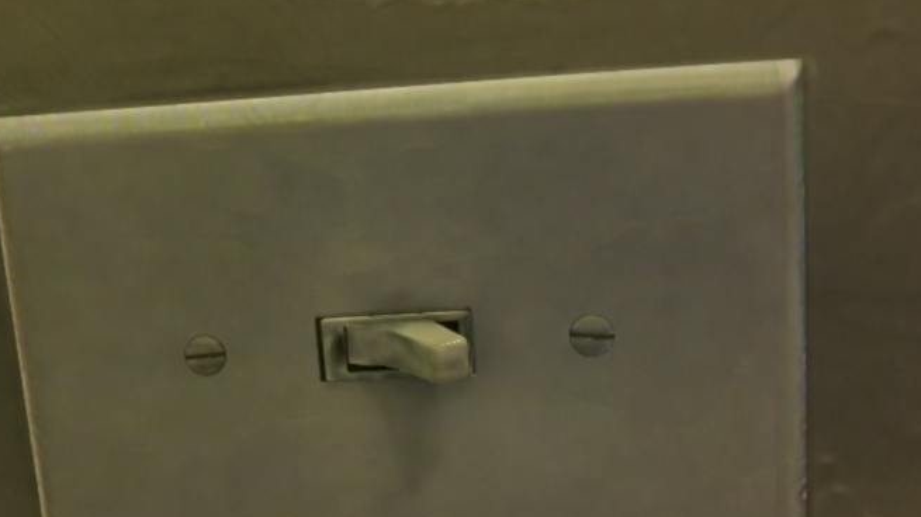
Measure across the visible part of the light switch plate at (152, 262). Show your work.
Real size ≈ 12.3 cm
Edge pixels: (19, 363), (805, 309)
Apparent size = √((805 − 19)² + (363 − 309)²) = 788 px
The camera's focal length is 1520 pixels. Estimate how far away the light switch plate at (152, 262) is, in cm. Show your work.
Depth = focal length × real size / apparent size = 1520 × 12.3 / 788 = 23.7 cm
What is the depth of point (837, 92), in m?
0.220
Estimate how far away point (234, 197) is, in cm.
23.4
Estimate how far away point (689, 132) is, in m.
0.221
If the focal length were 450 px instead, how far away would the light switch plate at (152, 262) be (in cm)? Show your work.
Depth = focal length × real size / apparent size = 450 × 12.3 / 788 = 7.0 cm
